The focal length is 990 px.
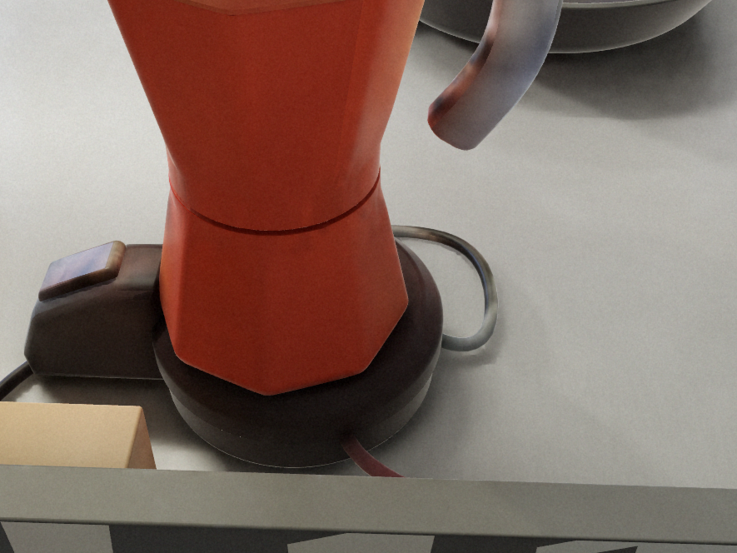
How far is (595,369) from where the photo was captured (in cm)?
46.0

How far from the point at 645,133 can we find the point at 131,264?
33.2 centimetres

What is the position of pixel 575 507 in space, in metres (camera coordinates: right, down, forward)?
(0.060, 0.067, 0.283)

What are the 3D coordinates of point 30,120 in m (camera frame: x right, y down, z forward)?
(-0.201, -0.093, 0.594)

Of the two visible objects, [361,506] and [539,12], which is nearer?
[361,506]

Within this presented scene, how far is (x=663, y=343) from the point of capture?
1.550ft

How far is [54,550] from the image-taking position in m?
0.33

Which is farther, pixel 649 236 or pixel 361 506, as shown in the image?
pixel 649 236

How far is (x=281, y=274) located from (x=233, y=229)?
0.02 metres

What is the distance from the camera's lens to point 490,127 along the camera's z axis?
0.34 meters

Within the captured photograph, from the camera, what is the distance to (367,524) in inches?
10.94

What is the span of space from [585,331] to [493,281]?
0.05 meters

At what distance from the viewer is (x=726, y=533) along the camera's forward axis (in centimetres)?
27.7

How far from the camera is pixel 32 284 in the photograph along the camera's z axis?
0.49m

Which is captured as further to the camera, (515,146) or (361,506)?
(515,146)

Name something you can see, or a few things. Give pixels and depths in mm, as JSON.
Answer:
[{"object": "red moka pot", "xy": [228, 83], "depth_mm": 288}]

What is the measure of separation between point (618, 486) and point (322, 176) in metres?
0.14

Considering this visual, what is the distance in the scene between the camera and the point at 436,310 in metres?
0.43
